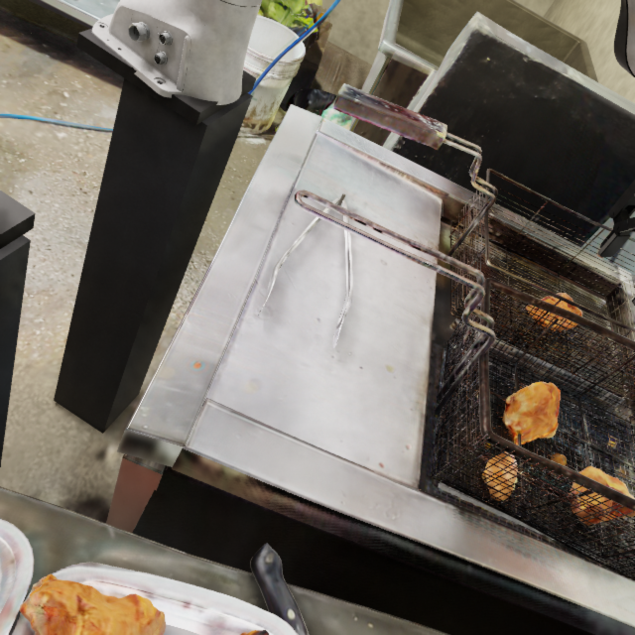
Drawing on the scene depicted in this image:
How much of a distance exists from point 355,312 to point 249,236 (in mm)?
161

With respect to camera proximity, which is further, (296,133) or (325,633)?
(296,133)

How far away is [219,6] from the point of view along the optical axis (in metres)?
0.82

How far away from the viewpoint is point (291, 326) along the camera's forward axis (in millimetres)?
729

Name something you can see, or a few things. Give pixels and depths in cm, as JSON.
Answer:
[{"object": "black handled kitchen knife", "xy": [262, 572], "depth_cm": 50.6}, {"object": "dark wire fryer basket", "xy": [608, 492], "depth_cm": 63.1}, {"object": "fried chicken", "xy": [536, 402], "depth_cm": 77.9}]

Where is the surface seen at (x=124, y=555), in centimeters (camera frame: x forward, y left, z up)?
(48.7, 14.7, -18.1)

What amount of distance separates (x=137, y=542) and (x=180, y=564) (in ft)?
0.12

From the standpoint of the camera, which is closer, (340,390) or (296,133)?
(340,390)

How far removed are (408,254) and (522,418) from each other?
0.29m

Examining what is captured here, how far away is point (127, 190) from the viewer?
3.397ft

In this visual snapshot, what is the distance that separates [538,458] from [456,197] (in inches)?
21.32

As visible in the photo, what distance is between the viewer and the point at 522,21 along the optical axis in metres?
2.26

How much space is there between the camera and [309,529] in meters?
0.63

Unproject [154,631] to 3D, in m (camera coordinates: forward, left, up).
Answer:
(0.416, 0.106, -0.204)

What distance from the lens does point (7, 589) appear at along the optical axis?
0.41 metres

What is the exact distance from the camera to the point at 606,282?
3.637ft

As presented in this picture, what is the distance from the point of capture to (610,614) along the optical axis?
2.084 ft

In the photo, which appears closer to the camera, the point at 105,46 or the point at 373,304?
the point at 373,304
